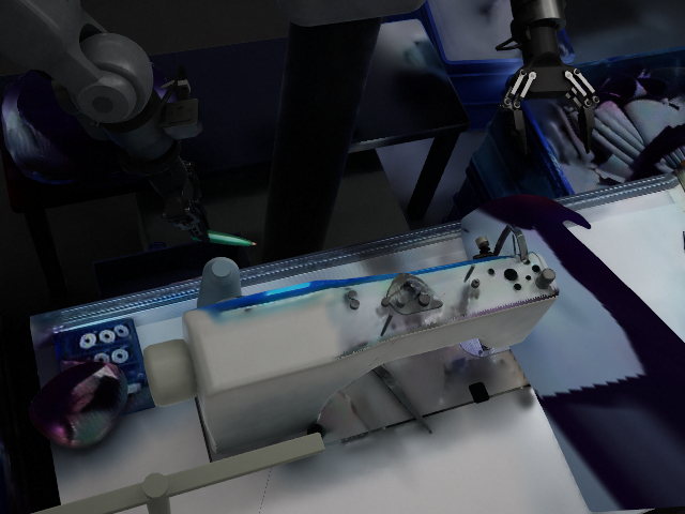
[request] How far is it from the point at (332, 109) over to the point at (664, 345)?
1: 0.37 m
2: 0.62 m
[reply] 2: 0.62 m
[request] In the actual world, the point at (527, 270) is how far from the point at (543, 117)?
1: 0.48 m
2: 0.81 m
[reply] 2: 0.81 m
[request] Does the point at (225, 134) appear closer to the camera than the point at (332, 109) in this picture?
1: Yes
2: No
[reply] 2: No
